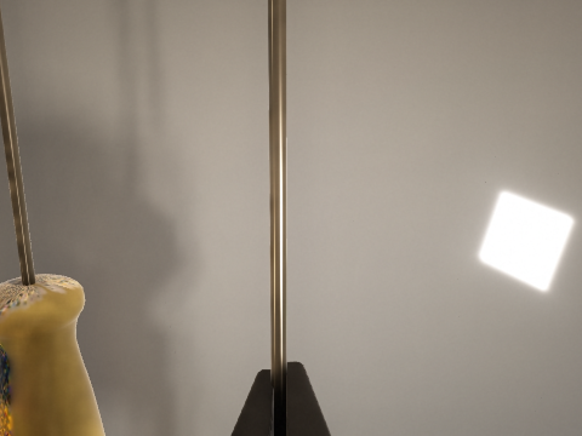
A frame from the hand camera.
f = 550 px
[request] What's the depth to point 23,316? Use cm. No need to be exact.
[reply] Roughly 13cm.
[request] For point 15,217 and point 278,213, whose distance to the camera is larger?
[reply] Point 15,217.
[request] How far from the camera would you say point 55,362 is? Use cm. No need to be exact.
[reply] Roughly 14cm.
